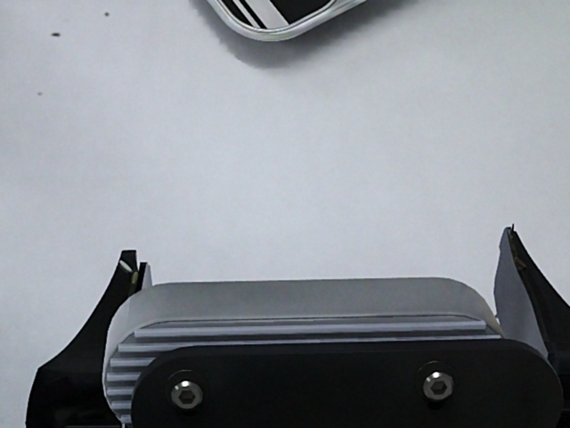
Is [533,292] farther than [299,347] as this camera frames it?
Yes

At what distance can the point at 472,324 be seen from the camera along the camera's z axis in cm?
26.2

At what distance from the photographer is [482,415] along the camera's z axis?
10.36 inches

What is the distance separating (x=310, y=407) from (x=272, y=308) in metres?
0.019

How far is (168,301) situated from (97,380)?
0.260 feet

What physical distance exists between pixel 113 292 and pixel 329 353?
0.438 ft

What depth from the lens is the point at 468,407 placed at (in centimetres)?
26.2

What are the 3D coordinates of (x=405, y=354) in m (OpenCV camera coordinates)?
(0.022, 0.025, 0.258)

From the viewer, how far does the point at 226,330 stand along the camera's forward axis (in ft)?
0.850

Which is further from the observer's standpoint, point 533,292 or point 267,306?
point 533,292

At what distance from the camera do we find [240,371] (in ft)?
0.843

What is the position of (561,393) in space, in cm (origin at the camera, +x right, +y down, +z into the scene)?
(5.1, 3.3, 26.3)

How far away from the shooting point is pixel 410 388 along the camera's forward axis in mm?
260

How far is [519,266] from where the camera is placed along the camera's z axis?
0.384 meters

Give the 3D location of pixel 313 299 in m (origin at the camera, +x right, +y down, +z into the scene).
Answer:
(0.005, 0.016, 0.267)

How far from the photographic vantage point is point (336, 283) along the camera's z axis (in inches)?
10.84

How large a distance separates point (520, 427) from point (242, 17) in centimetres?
32.0

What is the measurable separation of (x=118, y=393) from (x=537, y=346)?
0.134 metres

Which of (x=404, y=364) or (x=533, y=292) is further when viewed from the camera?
(x=533, y=292)

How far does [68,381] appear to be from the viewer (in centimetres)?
33.9
